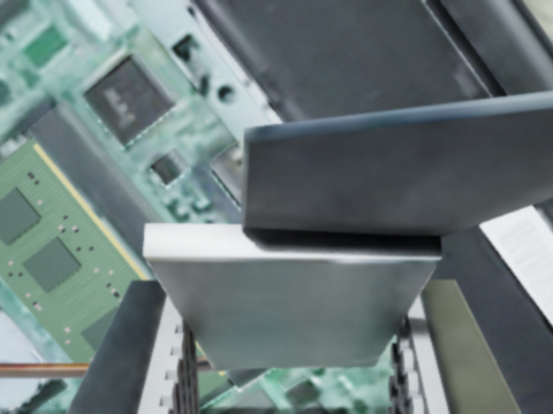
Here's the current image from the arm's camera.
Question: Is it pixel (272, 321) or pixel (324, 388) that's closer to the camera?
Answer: pixel (272, 321)

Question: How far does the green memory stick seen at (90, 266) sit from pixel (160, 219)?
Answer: around 2.0 cm

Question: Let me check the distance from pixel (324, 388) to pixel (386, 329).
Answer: around 8.4 cm

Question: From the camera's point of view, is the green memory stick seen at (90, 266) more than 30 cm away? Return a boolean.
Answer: false

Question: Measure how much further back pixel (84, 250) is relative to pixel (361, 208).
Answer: around 11.3 cm

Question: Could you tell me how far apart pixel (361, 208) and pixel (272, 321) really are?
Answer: around 3.4 cm

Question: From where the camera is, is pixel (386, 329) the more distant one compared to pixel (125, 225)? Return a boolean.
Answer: false

